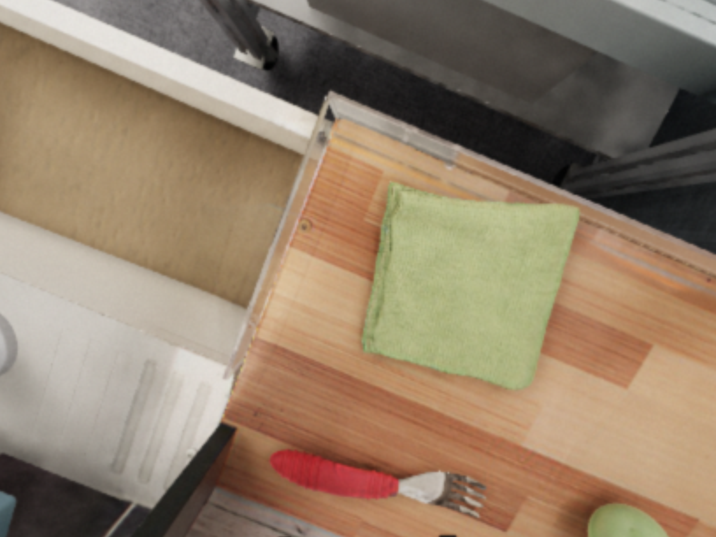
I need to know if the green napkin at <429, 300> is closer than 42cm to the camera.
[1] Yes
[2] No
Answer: [1]
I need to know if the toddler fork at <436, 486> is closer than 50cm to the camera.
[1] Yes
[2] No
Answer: [1]
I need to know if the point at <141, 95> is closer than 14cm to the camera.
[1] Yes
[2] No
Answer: [2]
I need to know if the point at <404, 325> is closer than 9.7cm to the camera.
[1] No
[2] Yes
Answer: [1]
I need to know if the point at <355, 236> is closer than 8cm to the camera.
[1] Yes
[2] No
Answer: [2]
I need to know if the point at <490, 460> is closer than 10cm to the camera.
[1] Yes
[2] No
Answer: [2]
